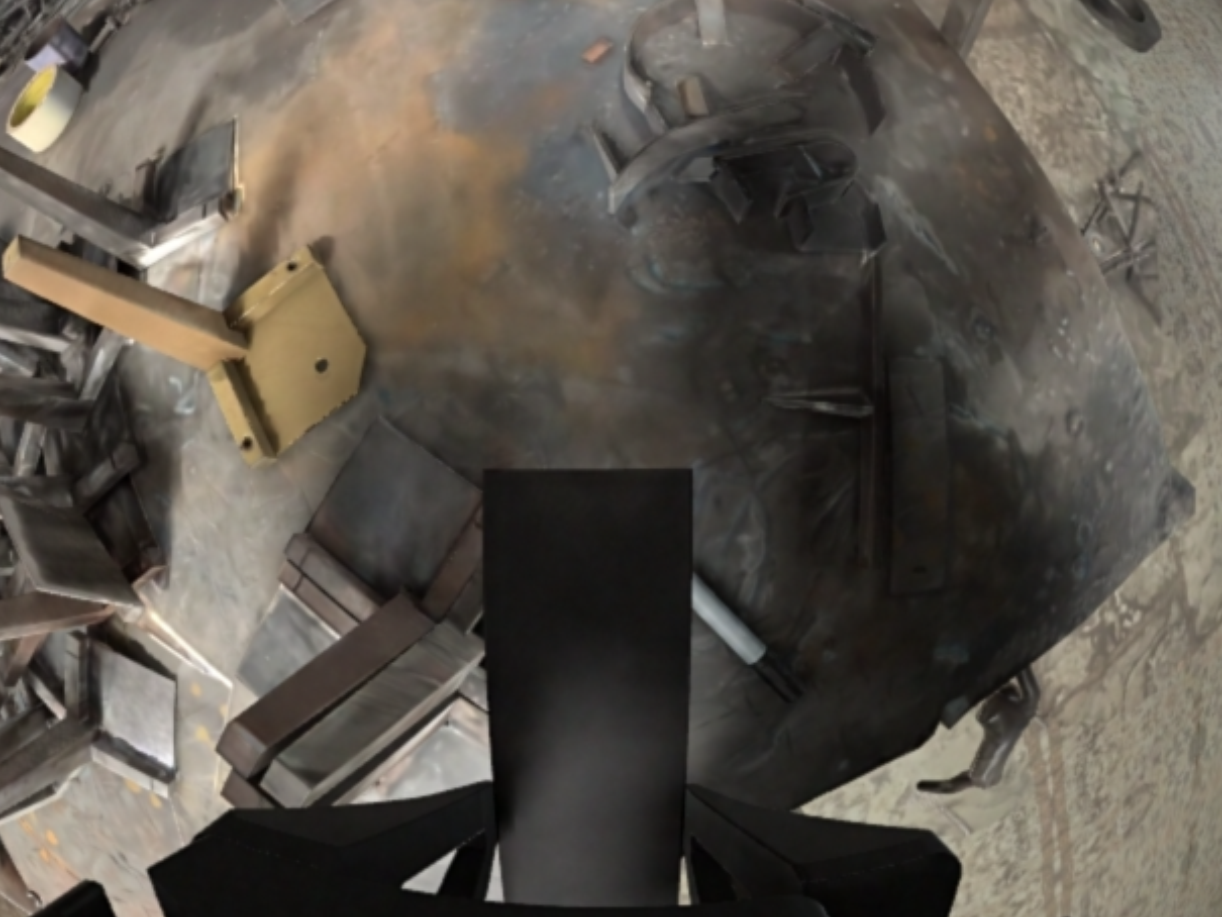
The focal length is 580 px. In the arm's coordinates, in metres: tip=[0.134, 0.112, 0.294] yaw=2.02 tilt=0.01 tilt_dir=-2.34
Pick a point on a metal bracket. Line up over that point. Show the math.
Metal bracket: pixel (293, 784)
Going straight down, the gripper lands at: (605, 615)
Error right in the picture ≈ -0.098 m
Error up in the picture ≈ -0.026 m
Picture right, in the arm's axes = (cos(yaw), sin(yaw)) = (cos(2.02), sin(2.02)) = (-0.434, 0.901)
Picture up, in the arm's axes = (-sin(yaw), cos(yaw)) = (-0.901, -0.434)
Move = error right × picture right + error up × picture up = -0.098 × (-0.434, 0.901) + (-0.026) × (-0.901, -0.434) = (0.066, -0.077) m
New position = tip + move = (0.134, 0.112) + (0.066, -0.077) = (0.200, 0.035) m
Distance to move = √(0.066² + (-0.077)²) = 0.101 m
Lined up already (within 0.02 m)? 0.101 ≥ 0.02, so no
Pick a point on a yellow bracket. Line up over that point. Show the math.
Yellow bracket: pixel (275, 362)
Going straight down, the gripper lands at: (605, 615)
Error right in the picture ≈ -0.231 m
Error up in the picture ≈ 0.159 m
Picture right, in the arm's axes = (cos(yaw), sin(yaw)) = (cos(2.02), sin(2.02)) = (-0.434, 0.901)
Picture up, in the arm's axes = (-sin(yaw), cos(yaw)) = (-0.901, -0.434)
Move = error right × picture right + error up × picture up = -0.231 × (-0.434, 0.901) + 0.159 × (-0.901, -0.434) = (-0.043, -0.277) m
New position = tip + move = (0.134, 0.112) + (-0.043, -0.277) = (0.091, -0.165) m
Distance to move = √((-0.043)² + (-0.277)²) = 0.280 m
Lined up already (within 0.02 m)? 0.280 ≥ 0.02, so no
